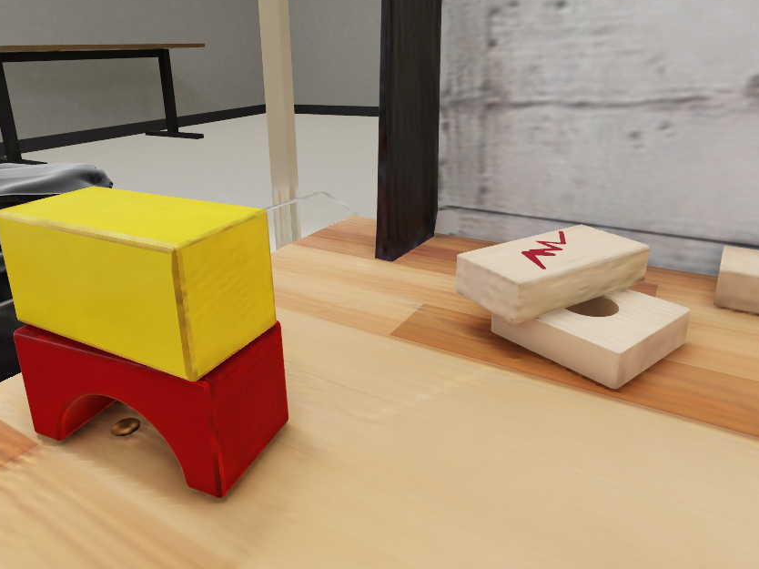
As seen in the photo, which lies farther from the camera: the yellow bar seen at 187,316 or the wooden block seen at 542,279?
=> wooden block
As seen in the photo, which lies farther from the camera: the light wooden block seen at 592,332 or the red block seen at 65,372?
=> light wooden block
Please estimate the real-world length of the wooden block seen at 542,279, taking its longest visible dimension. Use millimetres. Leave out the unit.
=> 65
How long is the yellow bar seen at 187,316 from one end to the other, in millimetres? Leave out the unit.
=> 65
